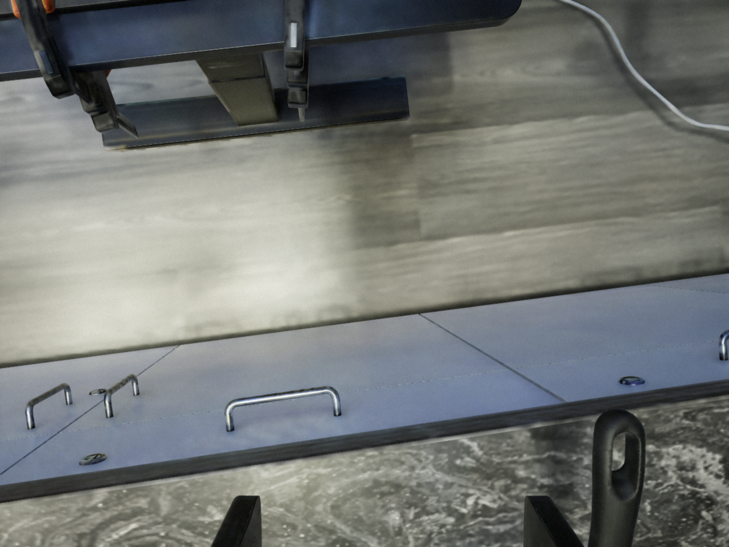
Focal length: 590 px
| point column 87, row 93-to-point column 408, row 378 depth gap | 0.144 metres. |
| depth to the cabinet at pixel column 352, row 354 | 0.861 metres. |
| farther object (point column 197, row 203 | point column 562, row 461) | Point column 197, row 203. |
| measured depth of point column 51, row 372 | 1.029 metres. |
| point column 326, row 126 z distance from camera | 1.219 metres. |
